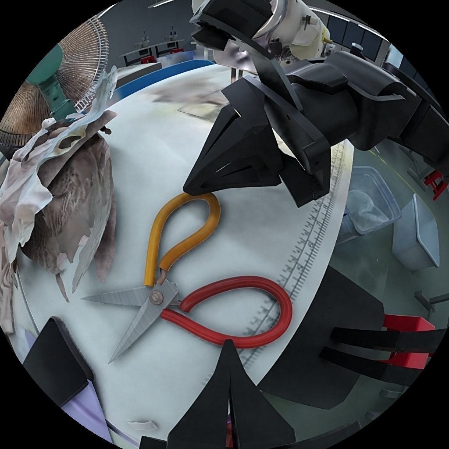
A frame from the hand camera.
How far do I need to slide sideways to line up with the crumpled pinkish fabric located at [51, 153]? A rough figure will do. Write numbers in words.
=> nineteen centimetres to the left
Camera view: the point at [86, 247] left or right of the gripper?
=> left
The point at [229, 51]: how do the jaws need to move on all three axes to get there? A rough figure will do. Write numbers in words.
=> zero centimetres to the right / twenty-nine centimetres up / fourteen centimetres forward
